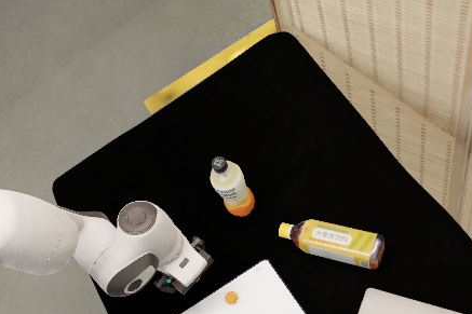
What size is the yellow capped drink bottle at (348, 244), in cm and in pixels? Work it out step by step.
Physical size ≈ 19.0 cm
Edges: (289, 230), (382, 253)
Size in pixels = √((382 - 289)² + (253 - 230)²) = 96 px
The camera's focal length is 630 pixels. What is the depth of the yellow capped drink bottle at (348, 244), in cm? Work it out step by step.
Distance from the camera = focal length × physical size / size in pixels = 630 × 19.0 / 96 = 124.7 cm
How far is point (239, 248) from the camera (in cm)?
139.4
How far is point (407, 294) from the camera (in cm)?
123.3
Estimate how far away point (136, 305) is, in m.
1.430
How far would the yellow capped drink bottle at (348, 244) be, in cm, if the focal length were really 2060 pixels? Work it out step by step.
Distance from the camera = focal length × physical size / size in pixels = 2060 × 19.0 / 96 = 407.7 cm
